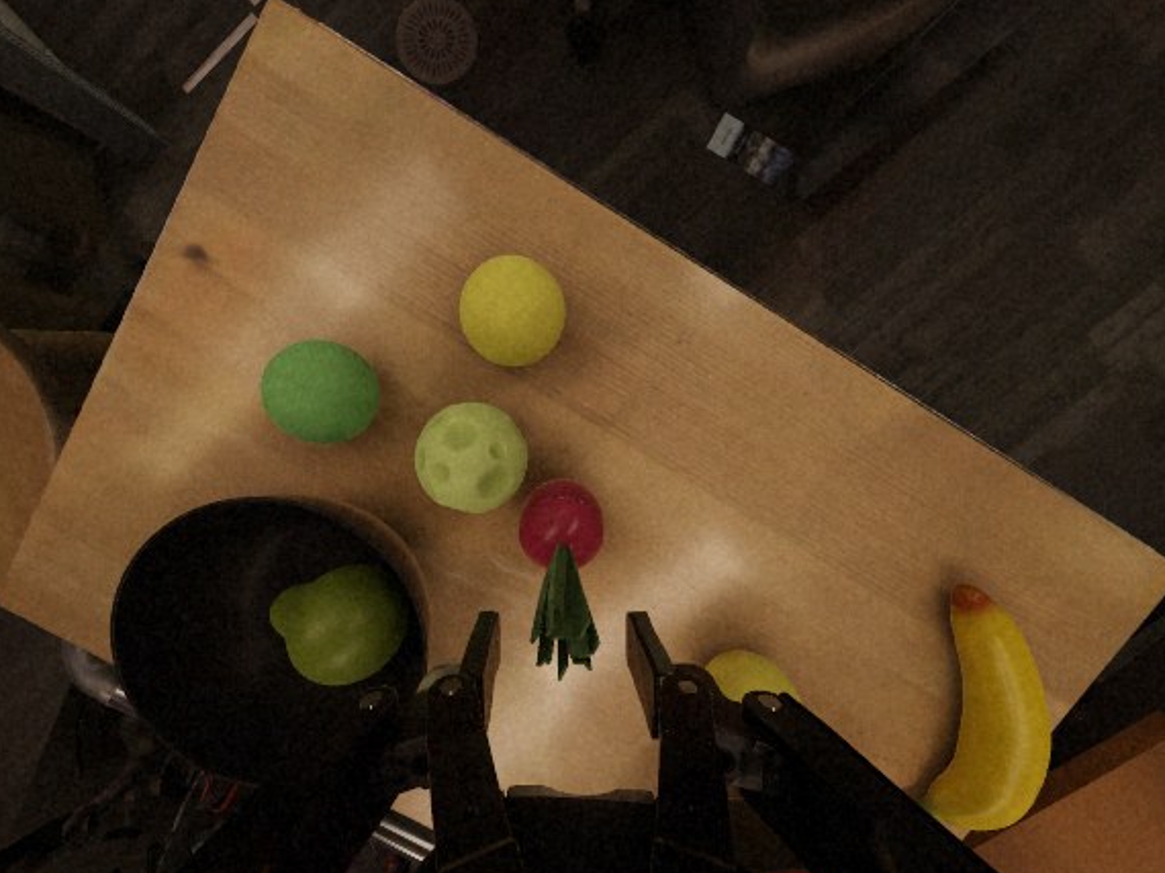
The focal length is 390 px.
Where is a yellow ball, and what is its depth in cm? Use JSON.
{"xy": [522, 291], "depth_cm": 19.3}
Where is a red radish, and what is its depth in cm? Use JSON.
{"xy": [556, 538], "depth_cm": 20.5}
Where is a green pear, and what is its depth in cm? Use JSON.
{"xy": [336, 645], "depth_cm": 20.4}
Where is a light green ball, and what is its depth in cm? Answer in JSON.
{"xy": [483, 471], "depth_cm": 19.8}
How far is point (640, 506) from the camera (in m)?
0.265
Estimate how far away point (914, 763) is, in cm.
28.5
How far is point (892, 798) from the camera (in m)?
0.075
